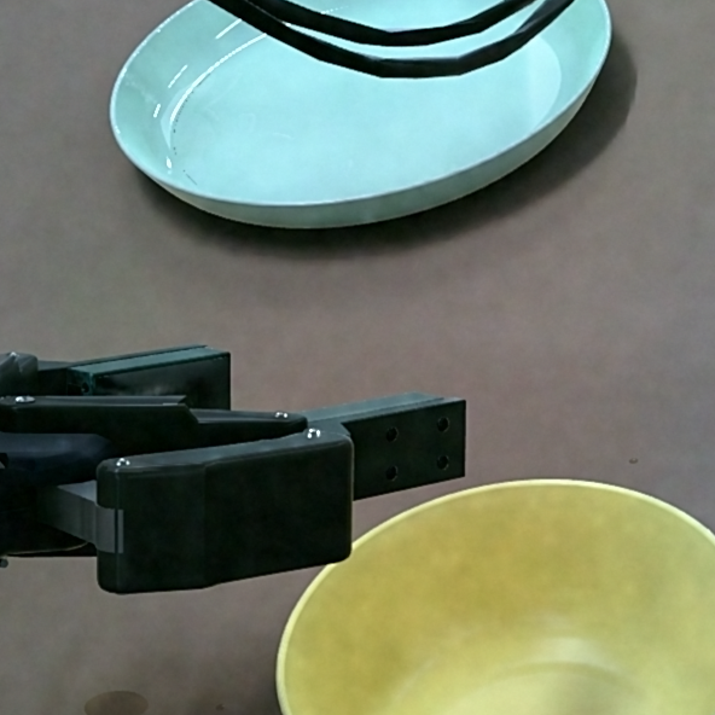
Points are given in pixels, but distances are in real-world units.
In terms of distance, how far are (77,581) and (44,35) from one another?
0.34 m

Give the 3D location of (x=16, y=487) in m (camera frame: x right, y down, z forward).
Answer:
(-0.071, 0.027, 0.526)

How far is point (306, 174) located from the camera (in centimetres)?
89.3

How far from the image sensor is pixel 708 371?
768 mm

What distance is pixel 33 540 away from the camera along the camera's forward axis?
531 mm

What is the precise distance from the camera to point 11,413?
1.805ft

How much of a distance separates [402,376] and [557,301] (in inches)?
2.28

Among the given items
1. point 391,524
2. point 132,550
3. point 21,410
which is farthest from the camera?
point 391,524

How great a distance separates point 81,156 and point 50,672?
0.28 m

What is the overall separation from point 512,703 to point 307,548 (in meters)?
0.15

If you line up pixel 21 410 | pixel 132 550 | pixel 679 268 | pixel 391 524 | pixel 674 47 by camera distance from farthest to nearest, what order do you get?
pixel 674 47 → pixel 679 268 → pixel 391 524 → pixel 21 410 → pixel 132 550

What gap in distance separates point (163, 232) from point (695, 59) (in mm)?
203

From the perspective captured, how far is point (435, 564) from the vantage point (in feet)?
2.21

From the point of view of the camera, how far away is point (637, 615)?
2.193 ft

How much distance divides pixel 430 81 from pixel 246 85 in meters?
0.07

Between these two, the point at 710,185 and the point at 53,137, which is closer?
the point at 710,185

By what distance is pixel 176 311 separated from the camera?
848mm

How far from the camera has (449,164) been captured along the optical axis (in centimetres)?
88.0

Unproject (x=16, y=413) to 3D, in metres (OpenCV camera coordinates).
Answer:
(-0.075, 0.012, 0.550)

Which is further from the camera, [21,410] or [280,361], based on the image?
[280,361]

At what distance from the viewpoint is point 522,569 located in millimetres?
677

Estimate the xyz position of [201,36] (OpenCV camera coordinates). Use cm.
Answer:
(-6.0, -12.4, 97.1)
